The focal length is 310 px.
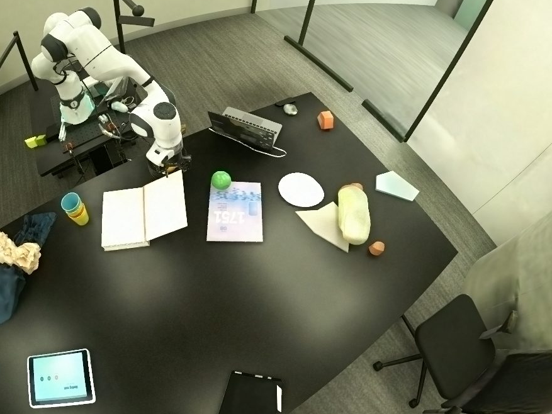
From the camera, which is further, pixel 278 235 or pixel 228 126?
pixel 228 126

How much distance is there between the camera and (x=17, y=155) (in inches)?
76.90

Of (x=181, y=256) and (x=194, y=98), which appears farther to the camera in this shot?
(x=194, y=98)

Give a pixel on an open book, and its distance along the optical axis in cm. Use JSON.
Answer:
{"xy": [153, 214], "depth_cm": 109.6}

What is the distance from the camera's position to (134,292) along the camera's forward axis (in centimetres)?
99.9

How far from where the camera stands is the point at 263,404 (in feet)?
2.822

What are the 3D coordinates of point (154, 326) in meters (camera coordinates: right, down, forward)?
(-0.417, 0.409, 0.955)

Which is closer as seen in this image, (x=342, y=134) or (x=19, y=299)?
(x=19, y=299)

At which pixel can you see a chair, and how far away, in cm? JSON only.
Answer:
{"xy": [466, 377], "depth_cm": 124.8}

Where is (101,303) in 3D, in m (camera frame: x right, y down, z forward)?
(-0.625, 0.346, 0.951)

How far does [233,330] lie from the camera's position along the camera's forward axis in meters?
1.000

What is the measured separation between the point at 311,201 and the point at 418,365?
1.382 metres

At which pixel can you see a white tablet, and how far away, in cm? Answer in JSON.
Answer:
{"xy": [51, 389], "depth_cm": 70.2}

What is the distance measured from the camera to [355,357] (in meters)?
1.013

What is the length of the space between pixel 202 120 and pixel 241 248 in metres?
1.619

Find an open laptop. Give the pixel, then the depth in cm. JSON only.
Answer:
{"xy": [240, 126], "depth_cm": 127.9}

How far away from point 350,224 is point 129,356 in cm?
94.7

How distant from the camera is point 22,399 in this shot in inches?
27.17

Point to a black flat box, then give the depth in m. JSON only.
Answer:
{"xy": [253, 396], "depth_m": 0.870}

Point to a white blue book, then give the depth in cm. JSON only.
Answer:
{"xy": [240, 214], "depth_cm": 121.9}

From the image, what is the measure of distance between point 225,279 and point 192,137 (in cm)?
69.2

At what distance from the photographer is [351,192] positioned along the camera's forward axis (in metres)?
1.271

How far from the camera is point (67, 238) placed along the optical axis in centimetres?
103.8
